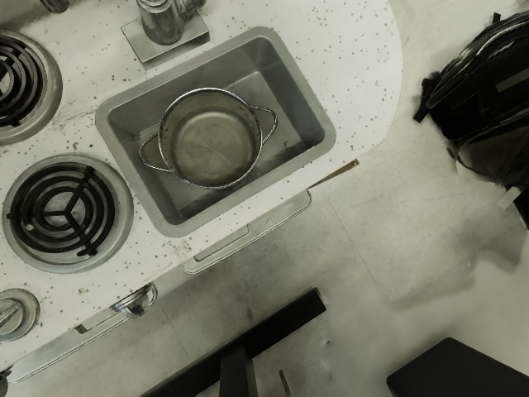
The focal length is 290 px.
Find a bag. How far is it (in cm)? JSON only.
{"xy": [487, 155], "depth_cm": 85.3}
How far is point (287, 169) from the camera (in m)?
0.364
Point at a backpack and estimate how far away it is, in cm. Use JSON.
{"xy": [465, 98], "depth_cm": 90.9}
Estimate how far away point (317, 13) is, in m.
0.392
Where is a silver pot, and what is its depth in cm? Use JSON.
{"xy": [197, 148], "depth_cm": 42.2}
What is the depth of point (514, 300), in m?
0.996
